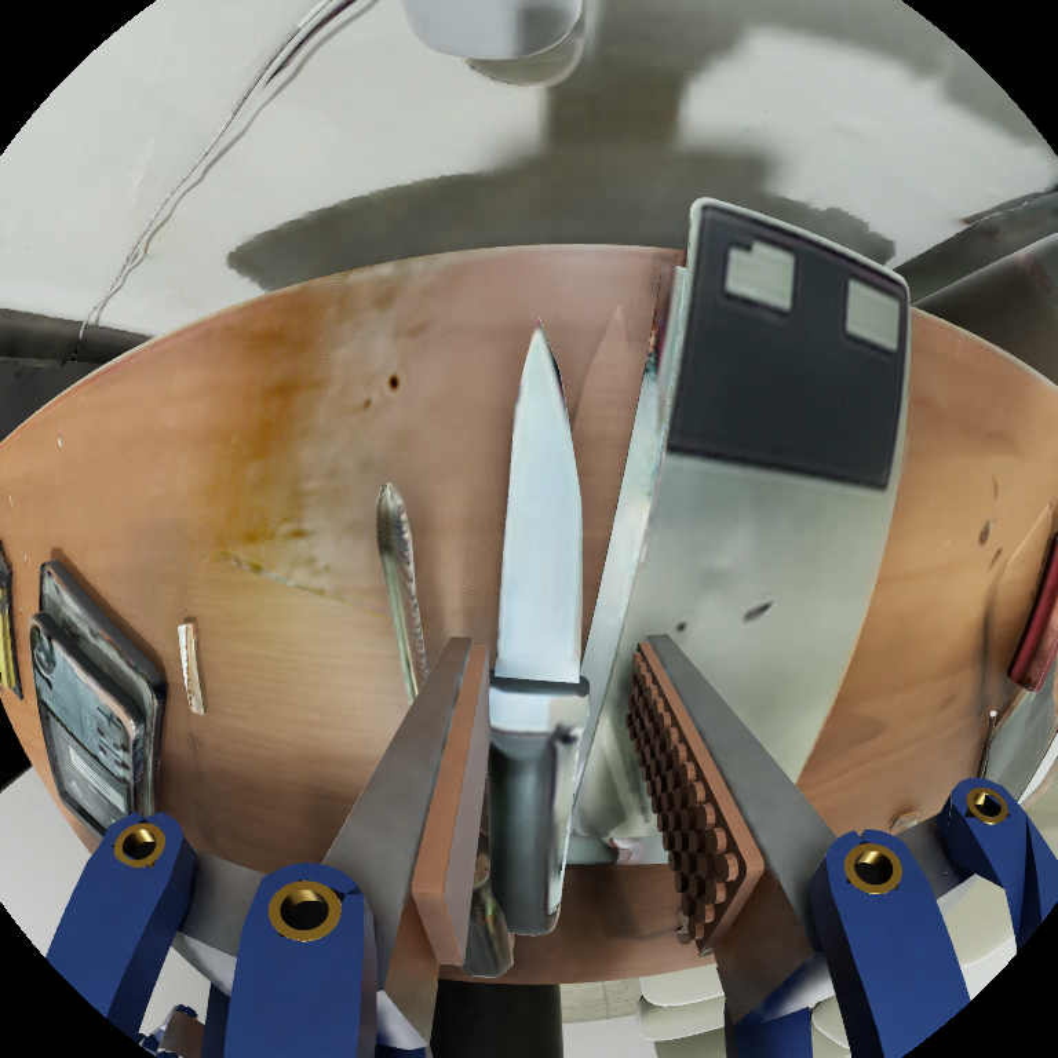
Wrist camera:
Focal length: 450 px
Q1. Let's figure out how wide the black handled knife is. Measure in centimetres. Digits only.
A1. 1.6

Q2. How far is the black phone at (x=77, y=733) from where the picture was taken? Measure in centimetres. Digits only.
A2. 8.8

